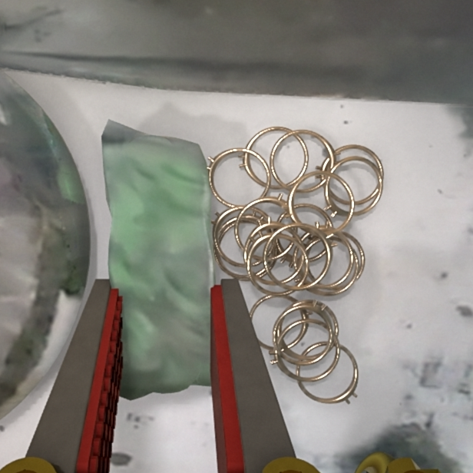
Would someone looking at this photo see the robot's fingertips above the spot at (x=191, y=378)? Yes
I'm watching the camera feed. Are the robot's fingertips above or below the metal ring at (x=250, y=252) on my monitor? Below
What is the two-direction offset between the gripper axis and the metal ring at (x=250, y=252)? 24 mm right / 14 mm up
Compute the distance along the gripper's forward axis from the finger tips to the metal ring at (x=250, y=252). Roughly 13 mm
